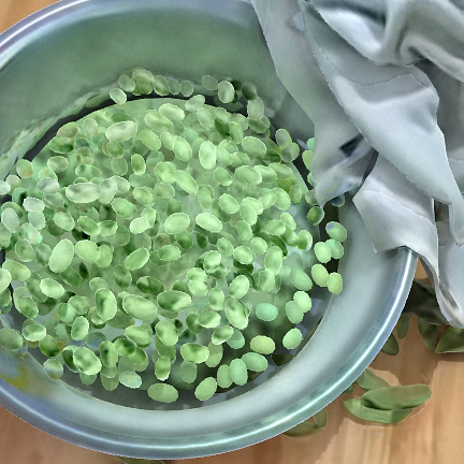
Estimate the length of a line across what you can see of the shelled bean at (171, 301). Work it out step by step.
Actual size ≈ 1.6 cm
Edges: (156, 301), (190, 301)
Apparent size = 190 − 156 = 34 px
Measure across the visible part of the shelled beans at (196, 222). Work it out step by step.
Actual size ≈ 18.9 cm
Edges: (16, 354), (299, 148)
Apparent size = √((299 − 16)² + (354 − 148)²) = 350 px
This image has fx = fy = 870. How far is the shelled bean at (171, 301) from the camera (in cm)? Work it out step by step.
Depth = focal length × actual size ÷ apparent size = 870 × 1.6 ÷ 34 = 40.9 cm
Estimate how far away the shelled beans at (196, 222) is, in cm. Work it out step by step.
Depth = focal length × actual size ÷ apparent size = 870 × 18.9 ÷ 350 = 47.0 cm
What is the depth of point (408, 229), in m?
0.432
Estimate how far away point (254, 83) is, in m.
0.501
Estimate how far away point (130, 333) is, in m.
0.417
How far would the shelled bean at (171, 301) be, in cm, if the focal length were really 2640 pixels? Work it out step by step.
Depth = focal length × actual size ÷ apparent size = 2640 × 1.6 ÷ 34 = 124.2 cm
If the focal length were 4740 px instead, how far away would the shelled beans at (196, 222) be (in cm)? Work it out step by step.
Depth = focal length × actual size ÷ apparent size = 4740 × 18.9 ÷ 350 = 256.0 cm
